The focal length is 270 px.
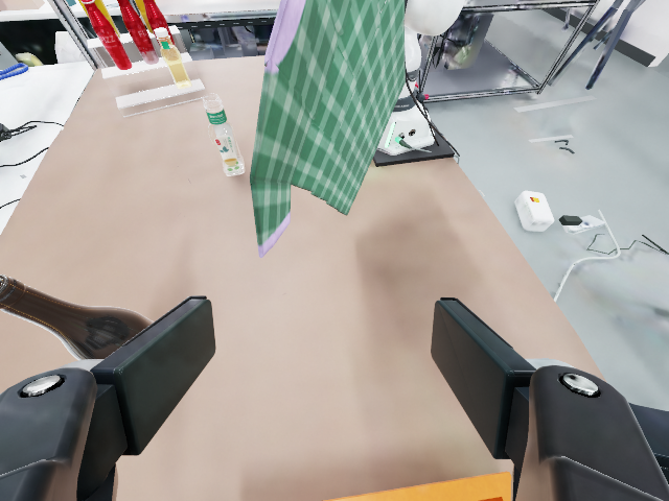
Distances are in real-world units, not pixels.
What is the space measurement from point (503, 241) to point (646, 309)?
53.57 inches

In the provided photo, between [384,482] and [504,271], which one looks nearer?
[384,482]

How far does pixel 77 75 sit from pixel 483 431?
165.7 centimetres

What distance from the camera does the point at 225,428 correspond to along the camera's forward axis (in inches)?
16.96

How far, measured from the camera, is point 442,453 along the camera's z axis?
0.418 meters

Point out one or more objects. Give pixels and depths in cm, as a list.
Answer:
- red bottle [131,14]: 81.0 cm
- clear bottle [229,152]: 69.4 cm
- white case [528,203]: 156.7 cm

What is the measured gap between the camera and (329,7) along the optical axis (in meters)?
0.242

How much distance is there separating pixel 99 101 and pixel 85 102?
1.89 inches

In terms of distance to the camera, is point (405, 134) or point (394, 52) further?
point (405, 134)

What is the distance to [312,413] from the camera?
0.444 meters

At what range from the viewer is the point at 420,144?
0.800 meters

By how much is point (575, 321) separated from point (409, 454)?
1352 millimetres

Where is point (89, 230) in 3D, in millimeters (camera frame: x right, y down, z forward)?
(-591, -49, 642)

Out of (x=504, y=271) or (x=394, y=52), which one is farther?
(x=504, y=271)

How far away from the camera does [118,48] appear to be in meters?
0.846

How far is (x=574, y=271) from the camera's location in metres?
1.431

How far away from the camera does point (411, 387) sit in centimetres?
46.7

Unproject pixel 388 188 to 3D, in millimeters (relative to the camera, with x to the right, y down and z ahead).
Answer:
(149, -172, 736)
